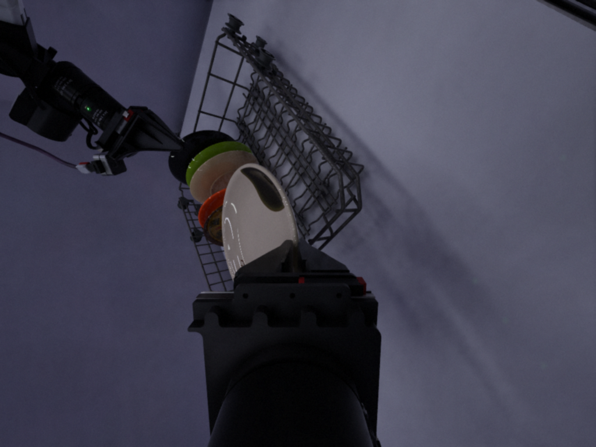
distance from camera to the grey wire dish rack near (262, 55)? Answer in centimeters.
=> Around 32.9 centimeters.
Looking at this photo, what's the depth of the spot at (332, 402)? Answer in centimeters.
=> Around 6.9 centimeters.
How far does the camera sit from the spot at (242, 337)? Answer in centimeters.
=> Around 9.1 centimeters.
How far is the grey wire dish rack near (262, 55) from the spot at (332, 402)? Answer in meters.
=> Around 0.406 meters.
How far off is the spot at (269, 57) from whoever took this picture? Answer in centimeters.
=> Around 32.8 centimeters.
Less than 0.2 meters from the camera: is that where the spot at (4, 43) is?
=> No.
